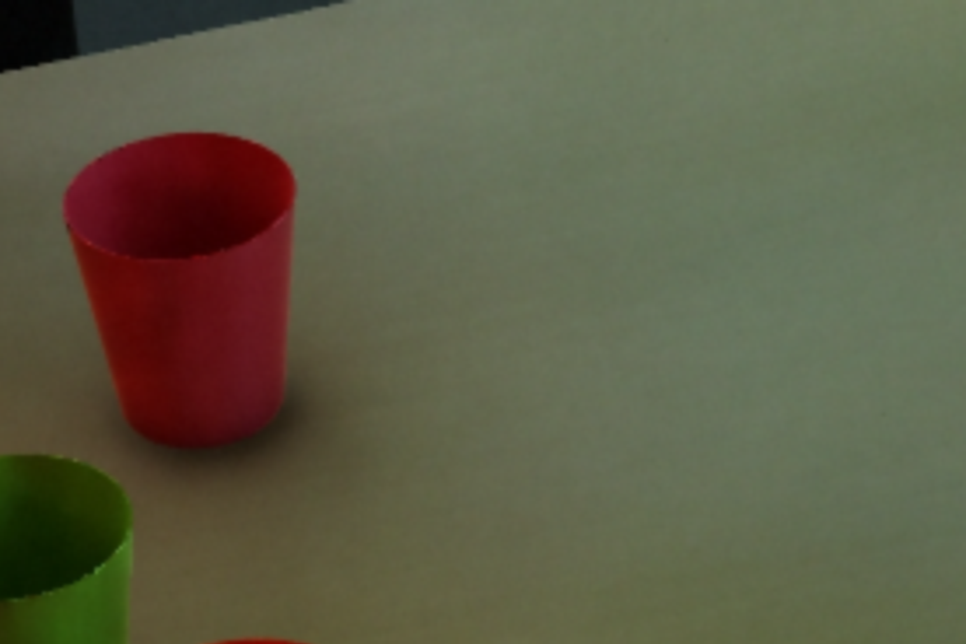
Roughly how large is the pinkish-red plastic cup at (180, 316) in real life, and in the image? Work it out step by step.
True size ≈ 10.3 cm
Edge pixels: (180, 133), (180, 447)
Size in the image = 447 − 133 = 314 px
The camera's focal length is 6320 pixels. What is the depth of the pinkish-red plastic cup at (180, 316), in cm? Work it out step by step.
Distance from the camera = focal length × true size ÷ size in the image = 6320 × 10.3 ÷ 314 = 207.3 cm
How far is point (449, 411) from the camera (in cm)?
207.3
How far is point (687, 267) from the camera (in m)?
2.128
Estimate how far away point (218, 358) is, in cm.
204.1
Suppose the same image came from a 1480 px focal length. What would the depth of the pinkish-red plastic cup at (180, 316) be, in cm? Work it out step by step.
Distance from the camera = focal length × true size ÷ size in the image = 1480 × 10.3 ÷ 314 = 48.5 cm
